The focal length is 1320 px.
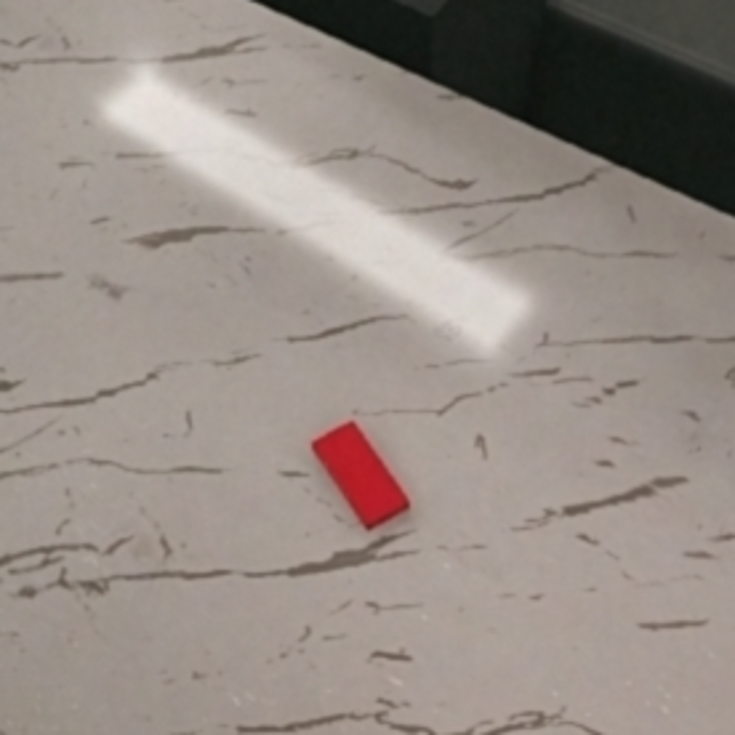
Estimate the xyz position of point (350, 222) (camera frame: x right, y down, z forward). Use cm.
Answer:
(-0.7, -6.3, 58.9)

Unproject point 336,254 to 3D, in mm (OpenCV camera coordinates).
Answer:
(-13, -49, 580)

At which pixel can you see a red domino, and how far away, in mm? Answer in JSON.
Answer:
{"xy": [339, 451], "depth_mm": 519}

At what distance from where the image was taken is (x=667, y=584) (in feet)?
1.60

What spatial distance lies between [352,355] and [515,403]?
0.07 m

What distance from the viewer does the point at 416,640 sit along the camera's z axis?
0.48m

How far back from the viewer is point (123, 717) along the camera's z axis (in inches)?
18.48

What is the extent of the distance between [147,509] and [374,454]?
0.09 meters

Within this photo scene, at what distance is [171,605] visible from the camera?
0.49m

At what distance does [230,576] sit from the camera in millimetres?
498

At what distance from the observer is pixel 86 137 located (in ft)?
2.04

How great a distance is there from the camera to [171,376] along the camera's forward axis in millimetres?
548

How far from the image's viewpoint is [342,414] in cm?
53.5
